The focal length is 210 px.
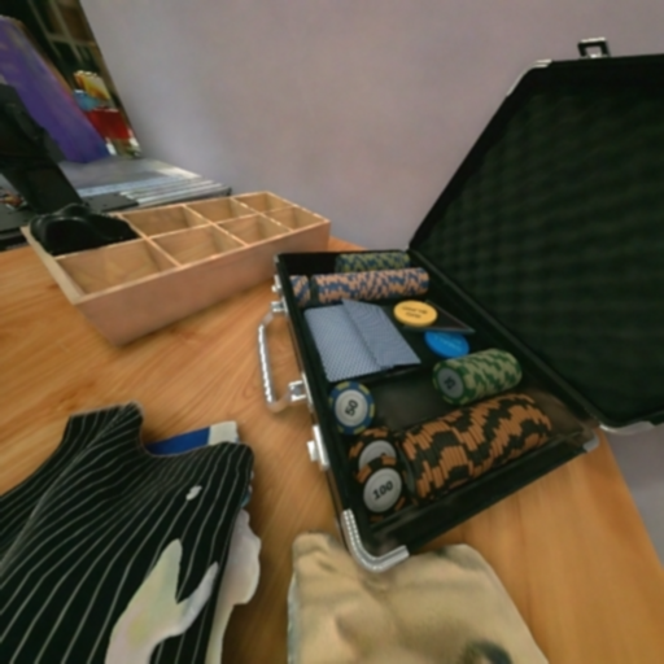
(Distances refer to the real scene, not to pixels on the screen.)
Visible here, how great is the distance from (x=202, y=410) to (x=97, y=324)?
0.115 metres

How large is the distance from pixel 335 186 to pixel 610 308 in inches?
17.39

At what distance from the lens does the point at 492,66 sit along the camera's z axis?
26.0cm

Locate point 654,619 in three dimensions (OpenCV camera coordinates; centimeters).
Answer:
(19.4, 17.3, 12.4)

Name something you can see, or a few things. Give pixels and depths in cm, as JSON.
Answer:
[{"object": "wooden compartment box", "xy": [127, 289], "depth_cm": 17.5}, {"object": "black striped garment", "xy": [59, 577], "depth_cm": 6.4}]

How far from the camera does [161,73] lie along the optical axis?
0.440 meters

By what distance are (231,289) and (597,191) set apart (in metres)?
0.373

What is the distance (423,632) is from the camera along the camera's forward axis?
9.2cm

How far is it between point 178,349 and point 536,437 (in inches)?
12.11

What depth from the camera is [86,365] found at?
0.179 m

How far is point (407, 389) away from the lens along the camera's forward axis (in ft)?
0.645

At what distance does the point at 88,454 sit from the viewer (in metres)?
0.104

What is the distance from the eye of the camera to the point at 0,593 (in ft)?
0.200

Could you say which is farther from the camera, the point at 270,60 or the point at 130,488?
the point at 270,60

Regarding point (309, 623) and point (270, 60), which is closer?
point (309, 623)

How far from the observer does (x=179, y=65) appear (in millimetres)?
415

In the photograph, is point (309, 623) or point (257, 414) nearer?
point (309, 623)

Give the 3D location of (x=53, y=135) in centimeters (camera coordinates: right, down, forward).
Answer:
(-61.9, -43.7, 45.8)
